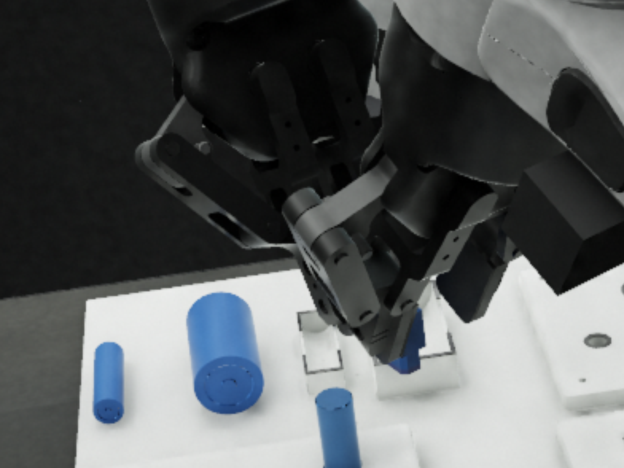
Which one is closer to the lens, point (585, 113) or the large blue cylinder seen at (236, 358), in this image?
point (585, 113)
Report the depth value at the thin blue cylinder seen at (102, 405). Measure in centimetres. Digits only.
77.4
How much is the distance from point (303, 467) to point (158, 406) in centimetres? Digits only.
10.4
How far is the thin blue cylinder seen at (102, 405) from point (449, 411) in centimetres? Digits only.
16.3
Please tell me the depth of the blue peg seen at (344, 444) as seen from the camera. Measure in centimetres. Digits only.
69.4
